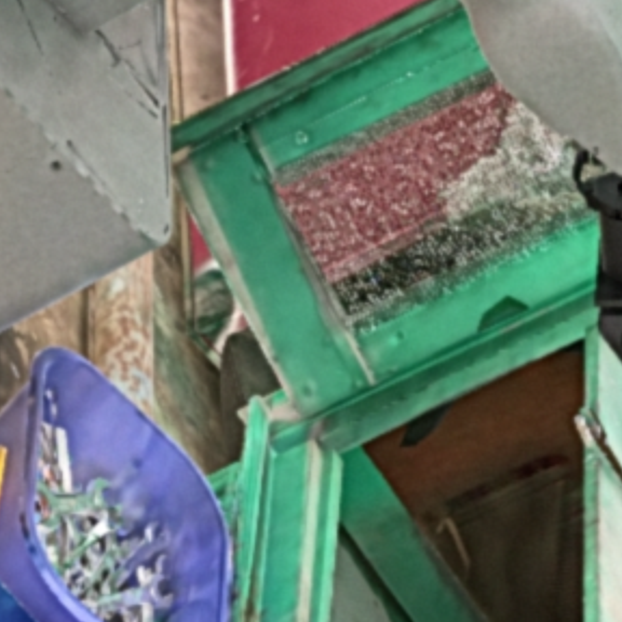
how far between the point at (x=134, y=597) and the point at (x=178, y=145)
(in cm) 40 centimeters
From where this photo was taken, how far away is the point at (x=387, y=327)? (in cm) 455 centimeters
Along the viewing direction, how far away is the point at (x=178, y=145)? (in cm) 455 centimeters
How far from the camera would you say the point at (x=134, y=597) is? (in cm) 438 centimeters
